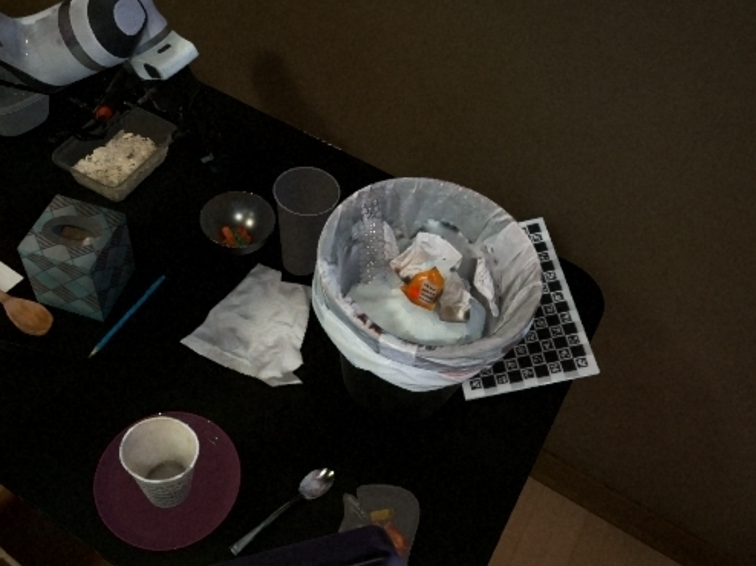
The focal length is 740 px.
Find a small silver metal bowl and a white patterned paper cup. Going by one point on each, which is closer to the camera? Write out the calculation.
Small silver metal bowl: pixel (225, 205), depth ≈ 124.4 cm
White patterned paper cup: pixel (159, 444), depth ≈ 95.2 cm
Depths: 95.2 < 124.4
Answer: white patterned paper cup
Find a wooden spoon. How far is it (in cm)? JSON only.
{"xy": [23, 314], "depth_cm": 111.0}
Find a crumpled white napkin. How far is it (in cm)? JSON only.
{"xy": [265, 334], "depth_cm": 112.7}
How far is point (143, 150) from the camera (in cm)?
132.1
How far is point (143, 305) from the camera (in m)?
1.147
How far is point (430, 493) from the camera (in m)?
1.006
